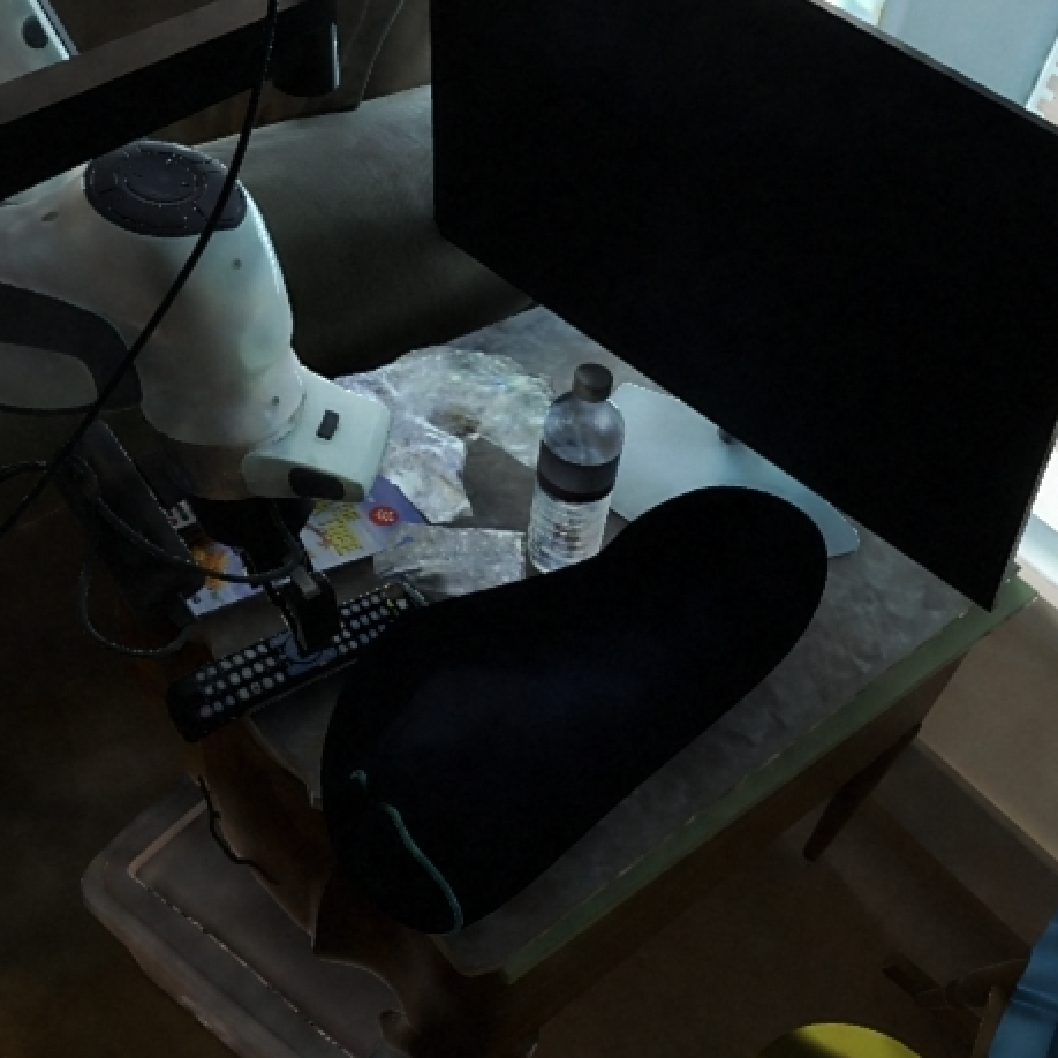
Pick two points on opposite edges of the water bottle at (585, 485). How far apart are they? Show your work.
Actual size ~ 6.0 cm
Edge pixels: (537, 476), (612, 491)
Size in pixels = sqrt((612 - 537)**2 + (491 - 476)**2) = 76 px
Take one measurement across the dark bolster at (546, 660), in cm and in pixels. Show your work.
Actual size ~ 16.2 cm
Edge pixels: (485, 590), (648, 776)
Size in pixels = sqrt((648 - 485)**2 + (776 - 590)**2) = 247 px
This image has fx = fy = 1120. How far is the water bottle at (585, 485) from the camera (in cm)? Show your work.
Depth = focal length * actual size / size in pixels = 1120 * 6.0 / 76 = 88.4 cm
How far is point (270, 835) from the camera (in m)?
0.904
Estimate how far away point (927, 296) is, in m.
0.711
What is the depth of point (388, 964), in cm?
91.3
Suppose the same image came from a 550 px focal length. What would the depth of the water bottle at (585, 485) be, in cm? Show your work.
Depth = focal length * actual size / size in pixels = 550 * 6.0 / 76 = 43.4 cm
